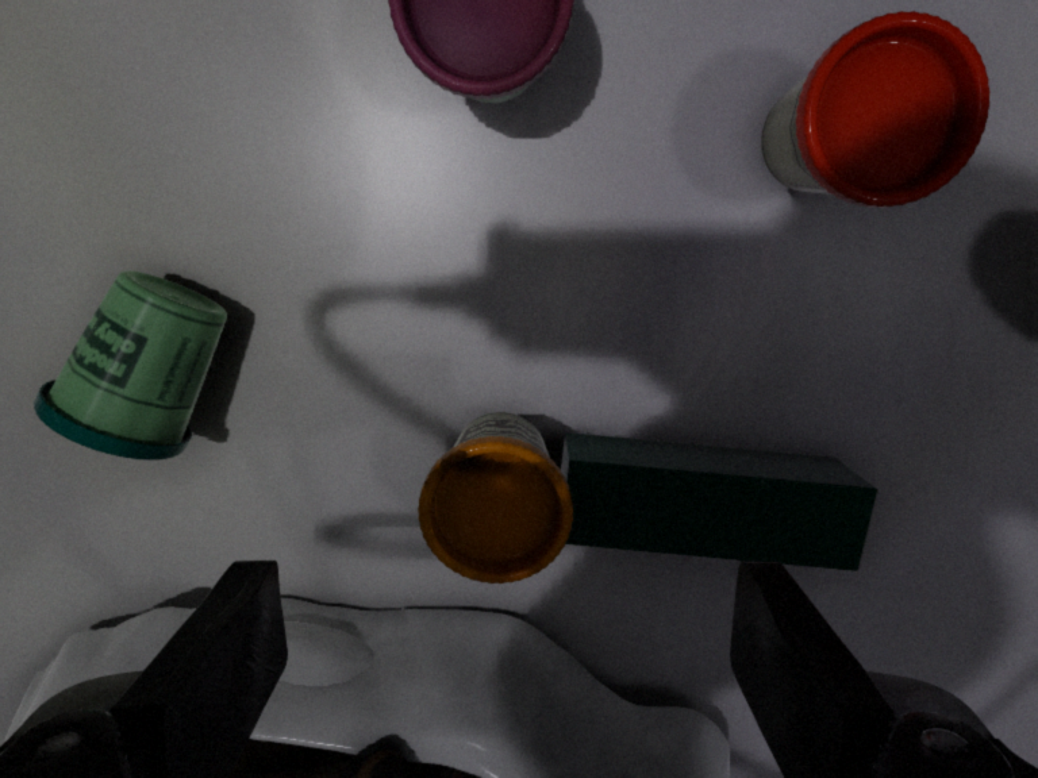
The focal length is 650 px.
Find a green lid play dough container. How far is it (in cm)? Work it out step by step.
Location: (166, 365)
Opposite edges: (107, 434), (167, 279)
Apparent size = sqrt((167 - 107)^2 + (434 - 279)^2) = 166 px
Physical size ≈ 6.2 cm
Distance = focal length * physical size / apparent size = 650 * 6.2 / 166 = 24.3 cm
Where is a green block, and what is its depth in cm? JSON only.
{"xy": [757, 513], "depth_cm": 23.7}
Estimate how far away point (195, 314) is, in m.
0.225
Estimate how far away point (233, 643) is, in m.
0.096
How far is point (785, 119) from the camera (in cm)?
20.8
